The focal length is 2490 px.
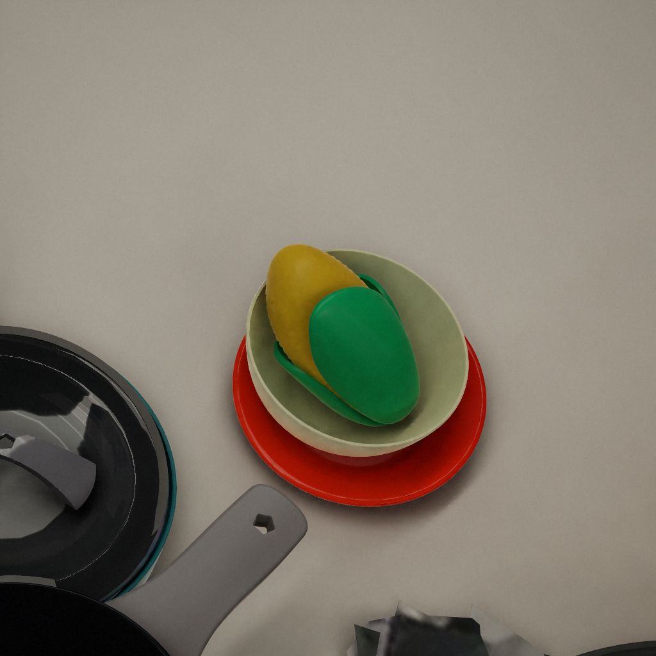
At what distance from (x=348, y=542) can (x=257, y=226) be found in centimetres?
13.5

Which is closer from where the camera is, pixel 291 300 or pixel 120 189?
pixel 291 300

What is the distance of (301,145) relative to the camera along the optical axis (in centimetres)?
97.5

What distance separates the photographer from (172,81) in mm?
976

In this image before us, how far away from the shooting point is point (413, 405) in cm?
89.1

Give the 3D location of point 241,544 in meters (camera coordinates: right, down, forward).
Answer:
(-0.027, 0.069, 0.790)

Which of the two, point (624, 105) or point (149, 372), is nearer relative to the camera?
point (149, 372)

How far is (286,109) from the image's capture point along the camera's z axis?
0.983 m

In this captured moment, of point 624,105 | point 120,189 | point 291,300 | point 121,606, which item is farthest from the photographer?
point 624,105

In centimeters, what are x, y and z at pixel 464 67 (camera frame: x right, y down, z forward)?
(5.5, -10.6, 101.6)

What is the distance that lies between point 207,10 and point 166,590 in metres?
0.306

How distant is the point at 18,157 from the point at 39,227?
3.2 centimetres

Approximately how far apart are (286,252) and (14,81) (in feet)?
0.502

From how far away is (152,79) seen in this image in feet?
3.198

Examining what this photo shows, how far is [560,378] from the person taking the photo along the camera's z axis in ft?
3.105

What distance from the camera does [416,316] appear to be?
910 millimetres

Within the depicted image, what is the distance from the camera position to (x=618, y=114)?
3.356 feet
